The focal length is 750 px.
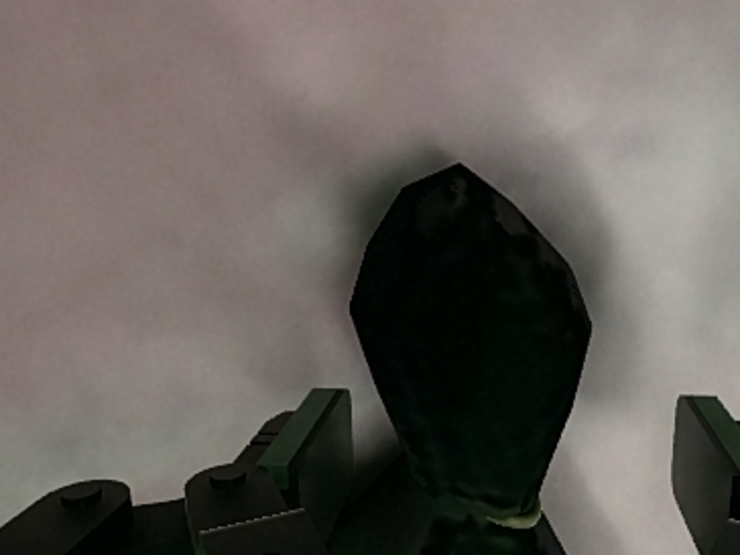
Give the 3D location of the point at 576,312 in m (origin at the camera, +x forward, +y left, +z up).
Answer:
(0.141, -0.041, -0.007)

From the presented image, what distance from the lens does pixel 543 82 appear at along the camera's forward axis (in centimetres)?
15.4

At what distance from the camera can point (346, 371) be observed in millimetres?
176

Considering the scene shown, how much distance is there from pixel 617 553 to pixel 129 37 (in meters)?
0.162

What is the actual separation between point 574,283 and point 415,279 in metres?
0.032

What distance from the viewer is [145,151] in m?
0.172

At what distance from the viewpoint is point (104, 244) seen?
0.587 feet

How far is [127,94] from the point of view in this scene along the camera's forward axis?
0.557 feet

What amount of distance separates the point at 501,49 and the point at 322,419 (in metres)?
0.083

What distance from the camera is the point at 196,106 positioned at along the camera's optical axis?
16.8cm

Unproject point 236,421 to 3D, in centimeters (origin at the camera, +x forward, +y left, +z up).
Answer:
(18.4, 3.1, -3.5)

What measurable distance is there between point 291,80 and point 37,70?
0.177 feet

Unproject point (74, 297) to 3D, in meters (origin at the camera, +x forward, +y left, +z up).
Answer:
(0.183, 0.066, -0.005)

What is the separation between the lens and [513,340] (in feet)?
0.450

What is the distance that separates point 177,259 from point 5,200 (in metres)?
0.039

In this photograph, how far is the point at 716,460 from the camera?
11.3 cm

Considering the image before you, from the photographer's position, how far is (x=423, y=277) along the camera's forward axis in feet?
0.452
